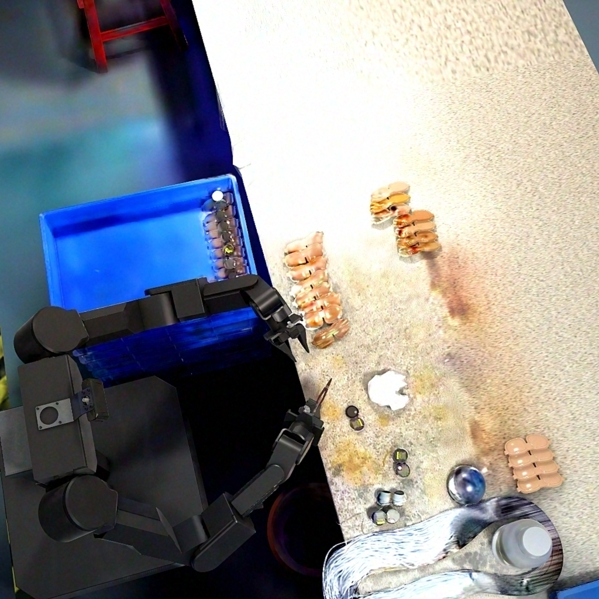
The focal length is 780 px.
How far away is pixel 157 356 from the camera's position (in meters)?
2.58

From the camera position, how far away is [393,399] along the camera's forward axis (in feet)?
6.97

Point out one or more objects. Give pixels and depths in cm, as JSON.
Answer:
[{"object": "red stool", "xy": [121, 31], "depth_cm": 323.2}, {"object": "bottle", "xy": [515, 547], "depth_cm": 183.8}, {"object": "white crumpled paper", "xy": [388, 383], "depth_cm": 211.7}]

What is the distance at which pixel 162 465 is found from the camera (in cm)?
253.0

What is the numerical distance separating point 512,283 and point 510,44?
845 mm

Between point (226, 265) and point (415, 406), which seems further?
point (226, 265)

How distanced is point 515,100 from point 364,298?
2.725ft

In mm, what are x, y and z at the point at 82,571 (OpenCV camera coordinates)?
(-668, 839, 2417)

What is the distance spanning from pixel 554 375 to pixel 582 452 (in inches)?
8.54

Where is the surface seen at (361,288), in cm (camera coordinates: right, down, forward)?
(17.8, -3.3, 226.3)

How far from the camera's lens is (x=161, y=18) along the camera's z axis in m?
3.23

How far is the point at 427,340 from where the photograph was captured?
2205 millimetres

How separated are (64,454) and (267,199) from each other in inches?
40.18

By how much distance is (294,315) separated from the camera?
2.06 meters

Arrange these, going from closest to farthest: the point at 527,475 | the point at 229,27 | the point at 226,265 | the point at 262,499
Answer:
the point at 262,499, the point at 527,475, the point at 226,265, the point at 229,27

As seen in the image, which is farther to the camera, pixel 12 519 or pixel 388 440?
pixel 12 519

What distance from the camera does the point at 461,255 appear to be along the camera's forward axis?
90.42 inches

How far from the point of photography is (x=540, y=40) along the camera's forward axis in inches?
100.93
